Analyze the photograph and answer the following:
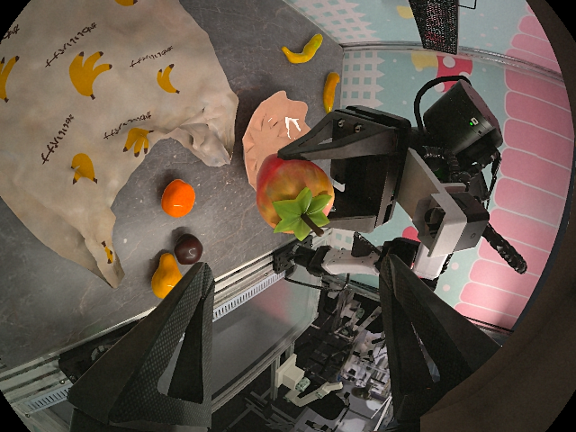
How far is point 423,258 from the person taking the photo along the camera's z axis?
35.4 centimetres

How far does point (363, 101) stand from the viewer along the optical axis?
31.10 inches

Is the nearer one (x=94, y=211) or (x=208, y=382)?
(x=208, y=382)

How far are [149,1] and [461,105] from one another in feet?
1.314

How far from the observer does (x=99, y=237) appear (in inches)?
9.05

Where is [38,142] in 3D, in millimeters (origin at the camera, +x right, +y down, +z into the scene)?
(-256, -75, 128)

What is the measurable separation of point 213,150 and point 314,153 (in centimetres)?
28.9

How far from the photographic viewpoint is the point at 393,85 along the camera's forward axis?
27.62 inches

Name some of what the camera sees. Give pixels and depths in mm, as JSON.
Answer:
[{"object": "red fruit", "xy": [306, 185], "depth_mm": 136}, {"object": "black wire basket", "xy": [418, 8], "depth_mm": 226}, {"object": "small orange", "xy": [174, 202], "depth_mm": 331}, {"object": "dark purple round fruit", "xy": [189, 254], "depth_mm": 385}]

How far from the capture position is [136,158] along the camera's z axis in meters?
0.247

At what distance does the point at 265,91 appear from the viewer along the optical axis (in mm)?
482

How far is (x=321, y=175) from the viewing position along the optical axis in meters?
0.147

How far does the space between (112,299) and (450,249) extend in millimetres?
463

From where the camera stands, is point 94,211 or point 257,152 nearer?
point 94,211

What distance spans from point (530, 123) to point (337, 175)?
840mm

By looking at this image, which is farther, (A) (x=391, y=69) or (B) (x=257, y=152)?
(A) (x=391, y=69)

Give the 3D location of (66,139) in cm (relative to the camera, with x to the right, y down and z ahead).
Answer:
(-24.7, -8.5, 16.3)

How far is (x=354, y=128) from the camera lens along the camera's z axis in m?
0.162
